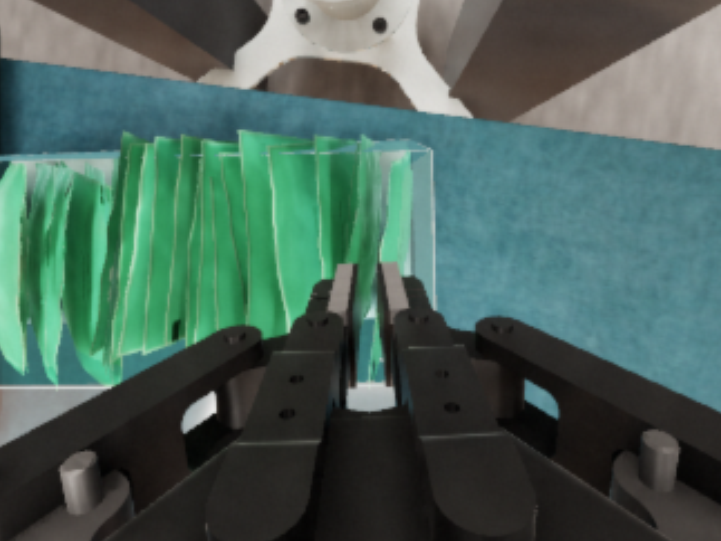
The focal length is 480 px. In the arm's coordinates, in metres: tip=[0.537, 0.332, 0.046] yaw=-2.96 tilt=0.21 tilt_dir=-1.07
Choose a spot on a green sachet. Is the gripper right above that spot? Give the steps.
Green sachet: at (393, 213)
Where the gripper would land: (382, 246)
Offset right in the image ≈ 0.007 m
Offset up in the image ≈ 0.023 m
Image right, in the arm's axes = (cos(yaw), sin(yaw)) = (cos(-2.96), sin(-2.96)) = (-0.984, -0.181)
Image up, in the arm's axes = (-sin(yaw), cos(yaw)) = (0.181, -0.984)
Move = offset right * image right + offset up * image up = 0.007 * (-0.984, -0.181) + 0.023 * (0.181, -0.984) = (-0.003, -0.024) m
Goal = tip + move = (0.537, 0.332) + (-0.003, -0.024) = (0.534, 0.308) m
Distance to move = sqrt((-0.003)^2 + (-0.024)^2) = 0.024 m
Lined up (within 0.02 m)? 0.024 >= 0.02, so no
